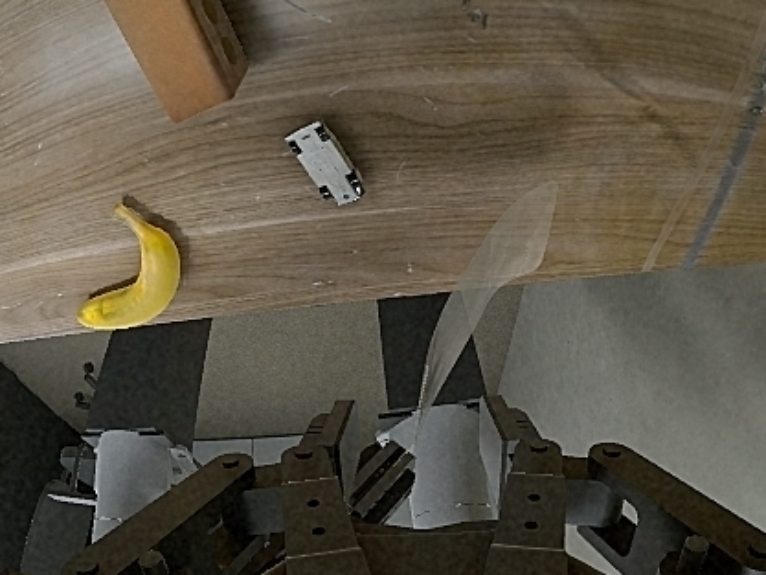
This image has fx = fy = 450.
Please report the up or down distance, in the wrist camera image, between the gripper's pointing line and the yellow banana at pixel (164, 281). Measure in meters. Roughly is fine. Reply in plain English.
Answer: Move 0.03 metres up.
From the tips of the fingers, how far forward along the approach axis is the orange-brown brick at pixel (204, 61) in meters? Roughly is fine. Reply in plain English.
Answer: 0.07 metres more.
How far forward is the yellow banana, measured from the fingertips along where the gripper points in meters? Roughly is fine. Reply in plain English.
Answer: 0.19 metres forward.
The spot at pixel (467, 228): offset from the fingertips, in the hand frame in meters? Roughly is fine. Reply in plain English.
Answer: Roughly 0.04 metres right, 0.07 metres up and 0.25 metres forward.
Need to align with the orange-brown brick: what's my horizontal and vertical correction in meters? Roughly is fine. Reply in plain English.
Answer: Roughly 0.11 metres left and 0.16 metres up.
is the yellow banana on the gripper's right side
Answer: No
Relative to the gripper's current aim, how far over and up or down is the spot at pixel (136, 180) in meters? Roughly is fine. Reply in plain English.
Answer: 0.21 metres left and 0.11 metres up should do it.
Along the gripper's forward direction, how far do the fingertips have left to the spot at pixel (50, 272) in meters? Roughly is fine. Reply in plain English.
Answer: Close to 0.20 metres.
